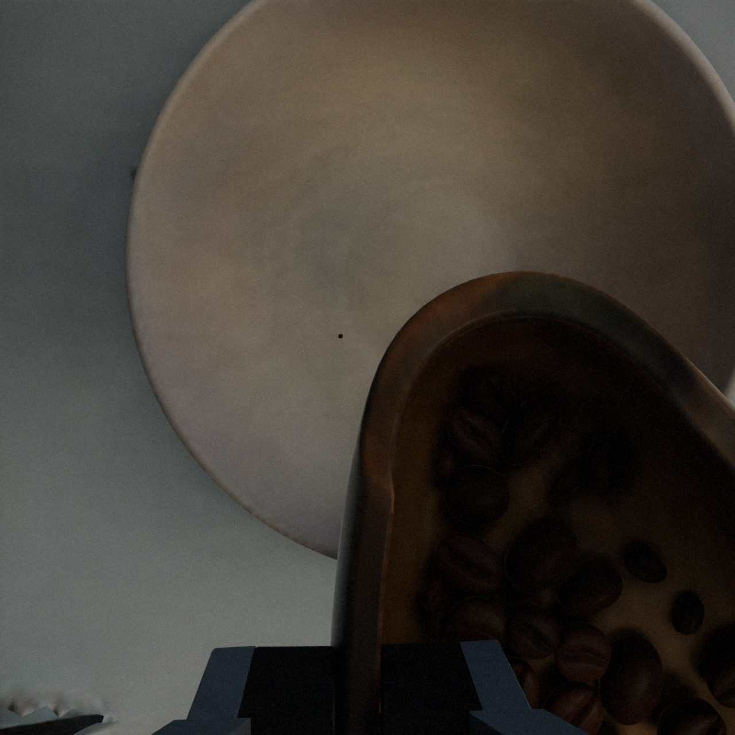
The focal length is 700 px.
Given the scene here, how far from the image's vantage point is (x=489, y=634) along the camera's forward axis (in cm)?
9.5

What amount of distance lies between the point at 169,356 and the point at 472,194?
8.8cm

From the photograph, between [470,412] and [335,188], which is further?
[335,188]

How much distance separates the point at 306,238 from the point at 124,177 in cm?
5.6

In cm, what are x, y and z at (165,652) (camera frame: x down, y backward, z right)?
(8.2, -20.2, -5.8)

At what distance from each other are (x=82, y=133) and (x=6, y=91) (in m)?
0.03

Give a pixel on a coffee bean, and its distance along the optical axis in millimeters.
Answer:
(634,701), 93 millimeters

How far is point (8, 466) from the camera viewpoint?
0.20 m

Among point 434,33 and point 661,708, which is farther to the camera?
point 434,33

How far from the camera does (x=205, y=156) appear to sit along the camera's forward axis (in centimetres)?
14.6

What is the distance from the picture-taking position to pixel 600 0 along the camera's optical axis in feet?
0.41

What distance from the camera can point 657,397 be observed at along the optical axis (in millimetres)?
86

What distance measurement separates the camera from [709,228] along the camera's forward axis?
135 mm

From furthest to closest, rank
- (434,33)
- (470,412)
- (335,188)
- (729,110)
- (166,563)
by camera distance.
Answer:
(166,563) → (335,188) → (434,33) → (729,110) → (470,412)

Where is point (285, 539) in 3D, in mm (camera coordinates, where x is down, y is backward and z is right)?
(48, -196, -23)

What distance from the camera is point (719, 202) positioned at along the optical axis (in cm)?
13.1

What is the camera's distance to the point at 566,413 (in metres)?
0.10

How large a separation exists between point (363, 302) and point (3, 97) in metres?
0.12
